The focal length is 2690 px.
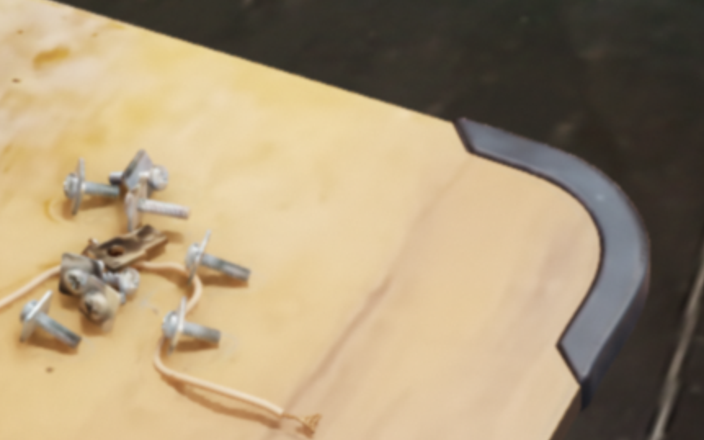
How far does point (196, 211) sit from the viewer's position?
2.582 ft

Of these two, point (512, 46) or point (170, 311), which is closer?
point (170, 311)

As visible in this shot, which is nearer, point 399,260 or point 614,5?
point 399,260

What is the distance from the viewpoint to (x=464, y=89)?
5.967ft

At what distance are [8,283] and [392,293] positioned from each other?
111 millimetres

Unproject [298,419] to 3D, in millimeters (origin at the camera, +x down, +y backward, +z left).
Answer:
(54, -726, 15)

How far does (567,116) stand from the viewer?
5.888ft

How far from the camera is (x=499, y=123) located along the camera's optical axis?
1.79m

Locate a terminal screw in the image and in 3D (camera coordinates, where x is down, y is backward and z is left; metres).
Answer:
(133,202), at (-0.005, -0.772, 0.063)

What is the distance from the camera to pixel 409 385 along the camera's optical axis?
29.02 inches

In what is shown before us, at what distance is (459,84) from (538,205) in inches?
41.16

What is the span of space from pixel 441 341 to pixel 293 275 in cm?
4.9

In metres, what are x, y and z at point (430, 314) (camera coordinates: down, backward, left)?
(0.026, -0.754, -0.022)

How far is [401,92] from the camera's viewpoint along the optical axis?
182.0 cm

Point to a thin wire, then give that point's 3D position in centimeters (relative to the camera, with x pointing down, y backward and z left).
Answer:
(280, 411), at (5.2, -72.7, 1.9)

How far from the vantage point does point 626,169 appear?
1.76 m

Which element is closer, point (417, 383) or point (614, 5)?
point (417, 383)

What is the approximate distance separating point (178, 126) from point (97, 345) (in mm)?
89

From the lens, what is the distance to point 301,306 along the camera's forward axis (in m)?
0.76
